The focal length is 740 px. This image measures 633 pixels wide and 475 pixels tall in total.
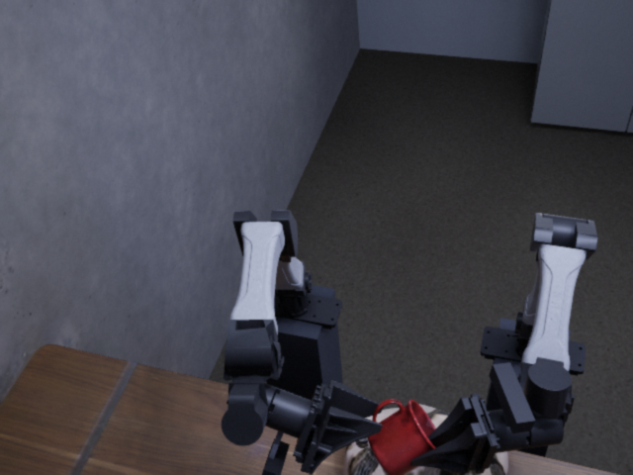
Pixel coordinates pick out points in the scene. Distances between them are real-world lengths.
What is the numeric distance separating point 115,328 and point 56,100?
624 mm

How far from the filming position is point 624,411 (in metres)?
2.32

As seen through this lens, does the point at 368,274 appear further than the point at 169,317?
Yes

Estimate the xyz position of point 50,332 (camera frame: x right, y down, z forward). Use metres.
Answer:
(-0.583, 0.210, 1.622)

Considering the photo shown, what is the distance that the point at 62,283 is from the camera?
1.64 metres

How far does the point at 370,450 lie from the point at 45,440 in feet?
2.10

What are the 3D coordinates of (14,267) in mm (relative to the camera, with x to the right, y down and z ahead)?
(-603, 60, 1475)

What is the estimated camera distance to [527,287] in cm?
269.1

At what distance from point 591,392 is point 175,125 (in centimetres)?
154.7

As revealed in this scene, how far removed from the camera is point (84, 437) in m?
1.42

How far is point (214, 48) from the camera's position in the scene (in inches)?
86.70

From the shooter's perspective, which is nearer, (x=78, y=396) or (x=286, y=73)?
(x=78, y=396)

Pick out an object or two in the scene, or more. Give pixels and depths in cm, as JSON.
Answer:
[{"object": "red cup", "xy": [400, 440], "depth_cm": 103.5}]

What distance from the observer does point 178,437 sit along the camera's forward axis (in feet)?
4.61

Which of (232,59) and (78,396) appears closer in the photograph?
(78,396)

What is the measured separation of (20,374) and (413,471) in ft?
2.79

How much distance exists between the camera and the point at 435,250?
2.85 metres

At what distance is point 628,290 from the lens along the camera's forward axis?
2.65 m
